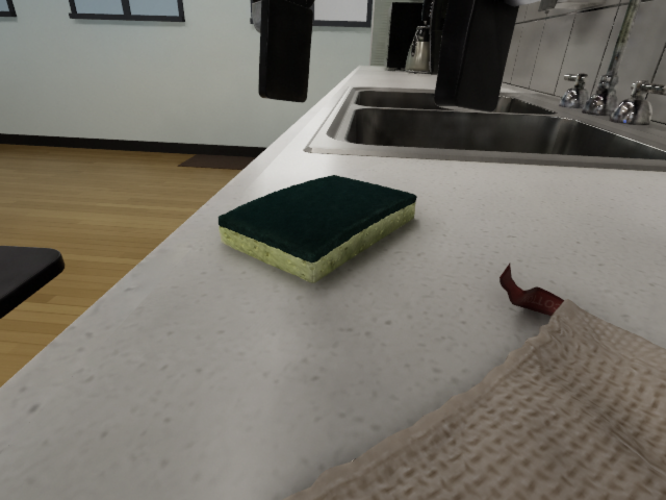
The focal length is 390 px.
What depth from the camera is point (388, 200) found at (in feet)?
0.781

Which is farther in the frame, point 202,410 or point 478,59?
point 202,410

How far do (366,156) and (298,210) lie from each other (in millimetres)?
217

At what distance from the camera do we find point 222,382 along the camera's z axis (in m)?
0.131

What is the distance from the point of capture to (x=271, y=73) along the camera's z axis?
162 millimetres

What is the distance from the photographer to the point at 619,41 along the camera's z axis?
69.4 cm

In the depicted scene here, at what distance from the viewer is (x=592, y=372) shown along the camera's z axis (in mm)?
138

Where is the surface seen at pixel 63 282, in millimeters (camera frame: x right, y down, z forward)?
(-1180, 144, 1707)

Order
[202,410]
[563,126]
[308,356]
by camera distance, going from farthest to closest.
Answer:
[563,126] > [308,356] > [202,410]

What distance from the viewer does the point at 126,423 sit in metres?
0.116

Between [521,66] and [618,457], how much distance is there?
5.115 ft

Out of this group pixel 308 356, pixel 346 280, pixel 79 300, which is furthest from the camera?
pixel 79 300

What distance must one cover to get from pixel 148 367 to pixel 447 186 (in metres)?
0.269

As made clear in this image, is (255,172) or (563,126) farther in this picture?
(563,126)

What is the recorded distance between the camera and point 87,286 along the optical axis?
1684 millimetres

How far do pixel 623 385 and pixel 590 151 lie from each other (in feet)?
2.181

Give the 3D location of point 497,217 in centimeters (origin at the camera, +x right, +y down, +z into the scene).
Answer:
(11.5, -2.3, 27.2)

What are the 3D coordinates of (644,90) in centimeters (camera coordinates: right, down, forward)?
(49.8, -25.5, 62.3)

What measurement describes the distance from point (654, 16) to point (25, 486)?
1.053m

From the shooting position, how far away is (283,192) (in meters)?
0.245

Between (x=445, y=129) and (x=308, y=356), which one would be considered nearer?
(x=308, y=356)

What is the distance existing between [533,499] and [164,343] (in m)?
0.126

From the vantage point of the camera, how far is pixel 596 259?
21.9cm
